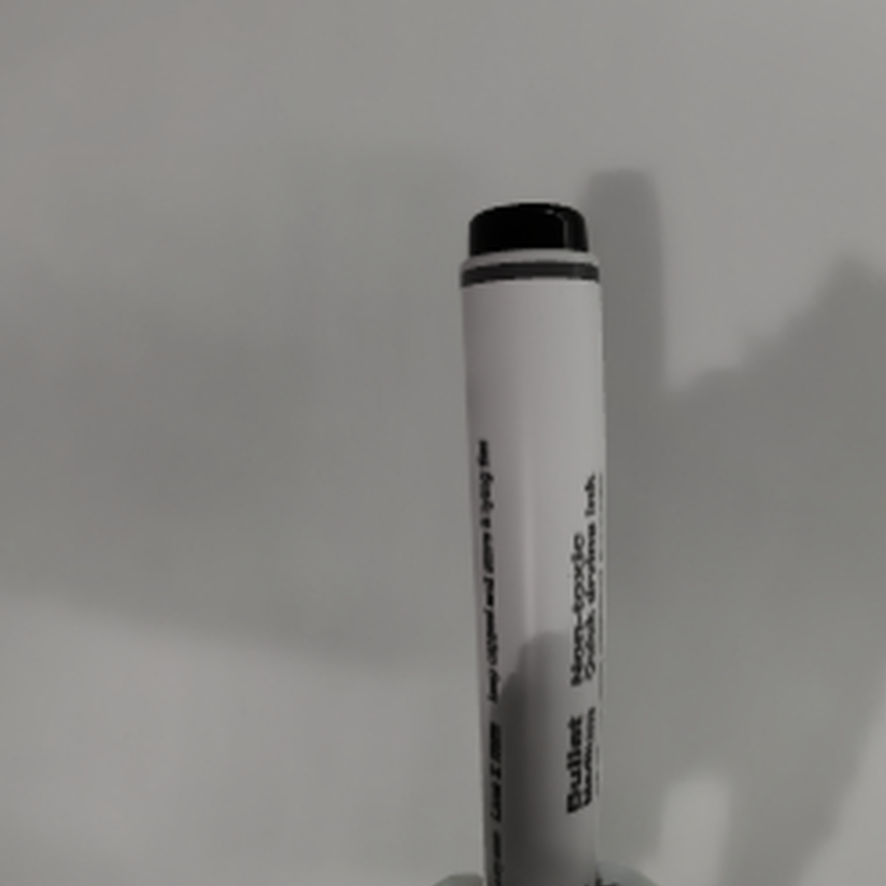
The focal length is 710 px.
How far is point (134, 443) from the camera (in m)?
0.132
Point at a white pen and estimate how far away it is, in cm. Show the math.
Location: (506, 330)
Opposite edges: (476, 622), (605, 616)
Apparent span = sqrt((605 - 476)^2 + (622 - 616)^2) = 129 px
Actual span: about 1.4 cm
Depth = focal length * actual span / apparent span = 710 * 1.4 / 129 = 7.7 cm
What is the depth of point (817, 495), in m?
0.138
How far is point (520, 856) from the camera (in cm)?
7.3
